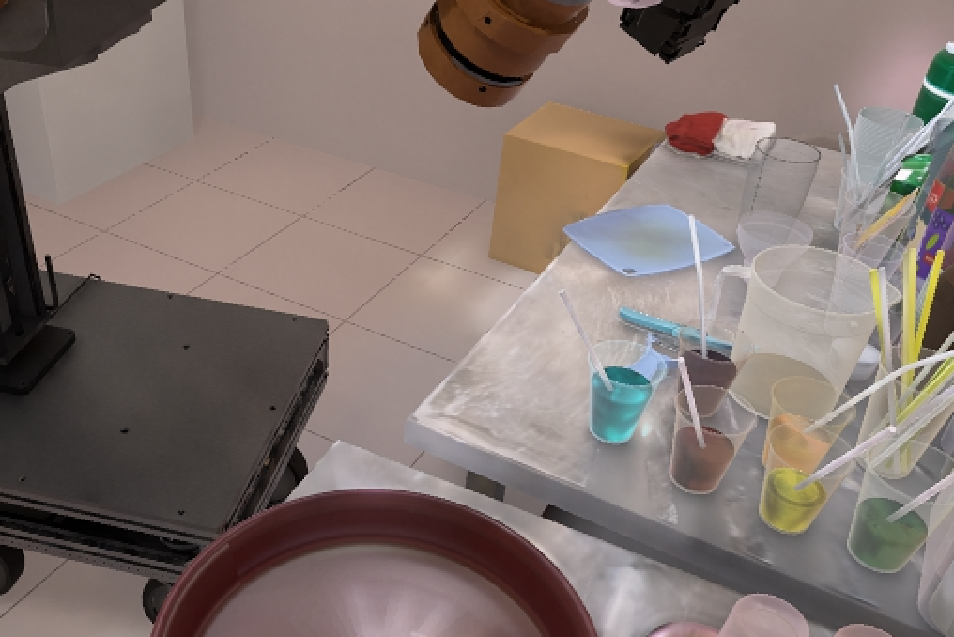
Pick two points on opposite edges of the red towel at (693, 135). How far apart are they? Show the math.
Actual size ≈ 9.6 cm
Edge pixels: (666, 139), (722, 131)
Size in pixels = √((722 - 666)² + (139 - 131)²) = 57 px
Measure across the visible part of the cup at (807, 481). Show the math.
Actual size ≈ 9.7 cm
Edge pixels: (801, 533), (815, 424)
Size in pixels = √((815 - 801)² + (533 - 424)²) = 110 px
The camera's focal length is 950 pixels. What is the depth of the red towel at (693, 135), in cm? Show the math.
Depth = focal length × actual size / size in pixels = 950 × 9.6 / 57 = 160.0 cm
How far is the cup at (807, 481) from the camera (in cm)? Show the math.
Depth = focal length × actual size / size in pixels = 950 × 9.7 / 110 = 83.8 cm
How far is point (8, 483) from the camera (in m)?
1.337
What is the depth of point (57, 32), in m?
1.030
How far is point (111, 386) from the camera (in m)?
1.525
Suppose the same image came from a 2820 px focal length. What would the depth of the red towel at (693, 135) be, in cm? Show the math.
Depth = focal length × actual size / size in pixels = 2820 × 9.6 / 57 = 474.9 cm
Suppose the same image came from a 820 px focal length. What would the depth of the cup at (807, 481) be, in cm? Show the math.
Depth = focal length × actual size / size in pixels = 820 × 9.7 / 110 = 72.3 cm
